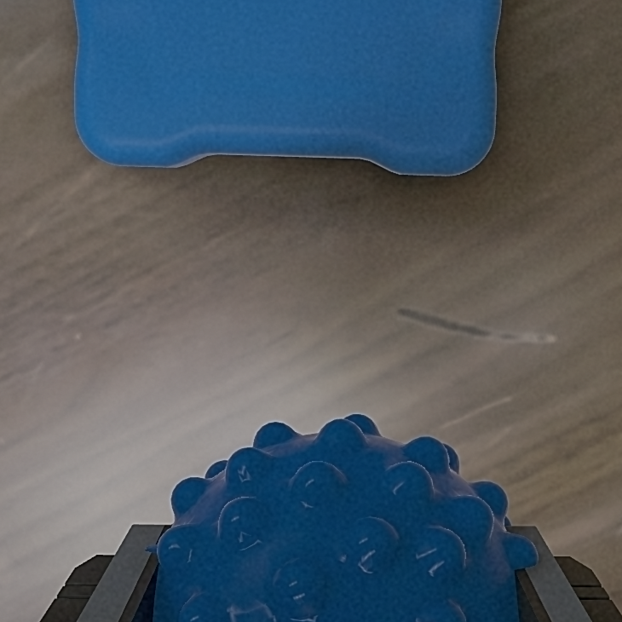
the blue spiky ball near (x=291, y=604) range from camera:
0.12 m
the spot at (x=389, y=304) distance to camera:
0.23 m
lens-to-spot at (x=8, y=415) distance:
0.24 m
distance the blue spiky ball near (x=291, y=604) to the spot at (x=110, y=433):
0.13 m
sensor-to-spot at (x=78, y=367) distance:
0.23 m
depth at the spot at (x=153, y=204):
0.23 m
